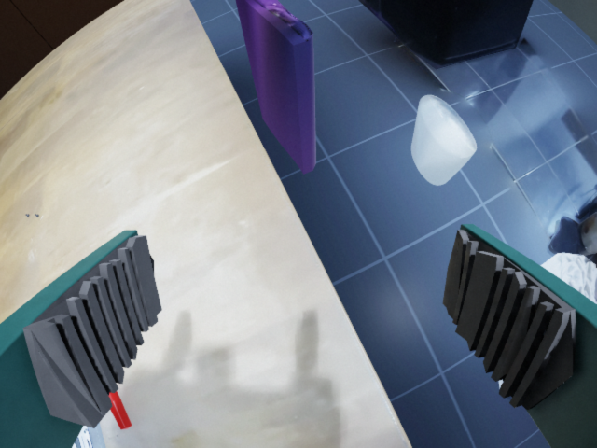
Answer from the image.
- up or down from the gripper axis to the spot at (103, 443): down
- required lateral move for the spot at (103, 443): left
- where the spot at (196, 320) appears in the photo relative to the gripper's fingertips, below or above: below
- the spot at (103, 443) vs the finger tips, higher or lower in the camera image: lower
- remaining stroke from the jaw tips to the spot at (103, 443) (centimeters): 5.5
